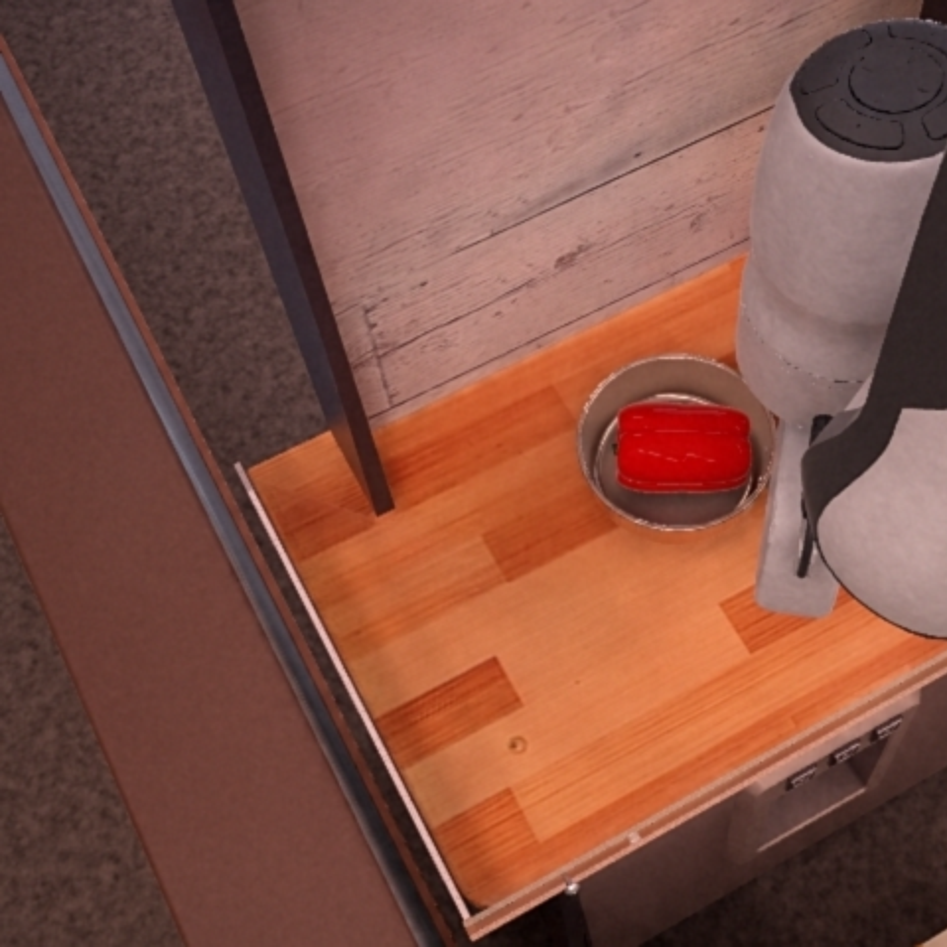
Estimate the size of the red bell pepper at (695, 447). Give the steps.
Physical size ≈ 7.1 cm
Edges: (611, 447), (751, 447)
Size in the image = 751 − 611 = 140 px
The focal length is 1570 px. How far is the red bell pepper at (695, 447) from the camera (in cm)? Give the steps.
Depth = focal length × physical size ÷ size in the image = 1570 × 7.1 ÷ 140 = 79.6 cm
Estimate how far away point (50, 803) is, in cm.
124.6
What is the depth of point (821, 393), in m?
0.641
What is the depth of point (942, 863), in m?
1.223
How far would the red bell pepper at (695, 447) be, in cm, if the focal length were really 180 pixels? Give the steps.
Depth = focal length × physical size ÷ size in the image = 180 × 7.1 ÷ 140 = 9.1 cm
